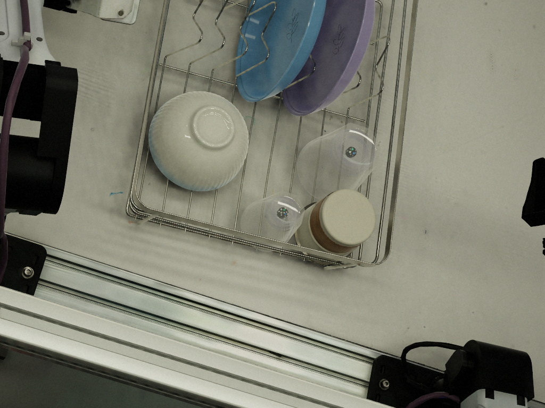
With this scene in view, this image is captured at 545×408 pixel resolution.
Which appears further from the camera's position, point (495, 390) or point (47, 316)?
point (495, 390)

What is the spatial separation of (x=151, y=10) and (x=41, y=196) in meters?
0.585

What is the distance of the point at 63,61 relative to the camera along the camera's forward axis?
1.626m

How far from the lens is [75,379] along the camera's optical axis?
4.992ft

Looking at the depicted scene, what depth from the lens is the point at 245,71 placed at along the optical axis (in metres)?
1.649

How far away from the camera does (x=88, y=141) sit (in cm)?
160.9

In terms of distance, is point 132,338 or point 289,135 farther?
point 289,135

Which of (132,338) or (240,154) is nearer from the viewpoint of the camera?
(132,338)

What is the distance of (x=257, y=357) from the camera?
5.249 ft

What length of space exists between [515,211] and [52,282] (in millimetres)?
606

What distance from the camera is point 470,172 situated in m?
1.772

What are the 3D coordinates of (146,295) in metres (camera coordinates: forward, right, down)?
(1.576, -0.142, 0.103)

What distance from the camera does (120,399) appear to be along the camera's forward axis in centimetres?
153.2

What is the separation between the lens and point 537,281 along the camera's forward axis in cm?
176.1

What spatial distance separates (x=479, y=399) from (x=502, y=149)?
41.2 centimetres

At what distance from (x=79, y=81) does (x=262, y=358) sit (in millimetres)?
387

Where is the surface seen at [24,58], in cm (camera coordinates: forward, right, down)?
(108.4, -19.2, -11.3)

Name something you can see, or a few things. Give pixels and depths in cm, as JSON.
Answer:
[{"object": "clear cup", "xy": [343, 154], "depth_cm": 158.9}, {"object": "metal wire dish rack", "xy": [163, 18], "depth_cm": 156.1}]
